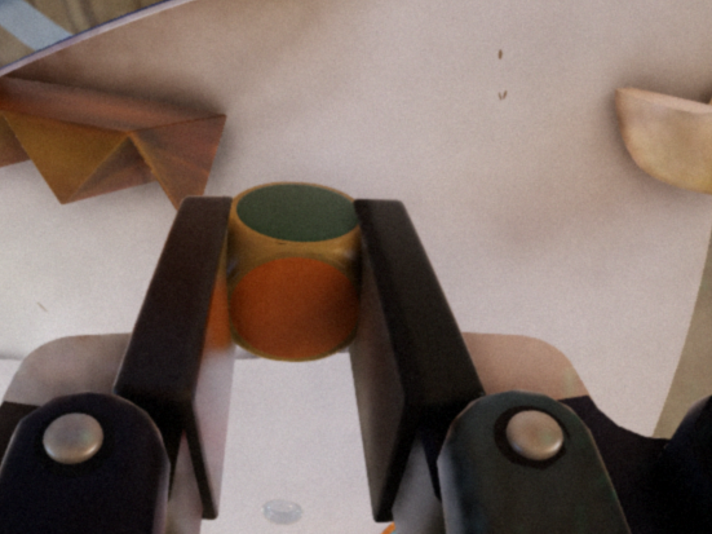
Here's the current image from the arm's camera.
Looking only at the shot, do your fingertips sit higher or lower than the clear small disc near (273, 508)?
In the shot, the fingertips appear higher than the clear small disc near (273, 508).
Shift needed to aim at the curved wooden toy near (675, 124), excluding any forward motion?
Roughly 8.4 centimetres to the right and 1.7 centimetres up.
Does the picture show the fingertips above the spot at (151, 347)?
Yes.
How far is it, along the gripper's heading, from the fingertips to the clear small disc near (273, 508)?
Approx. 4.4 centimetres.
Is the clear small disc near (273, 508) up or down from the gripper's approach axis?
For pointing at the clear small disc near (273, 508), the required vertical shift in the gripper's own frame is down.
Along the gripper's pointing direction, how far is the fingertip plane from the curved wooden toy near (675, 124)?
2.3 centimetres forward.
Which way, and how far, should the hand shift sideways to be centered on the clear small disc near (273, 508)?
About 0.6 centimetres to the left, I think.
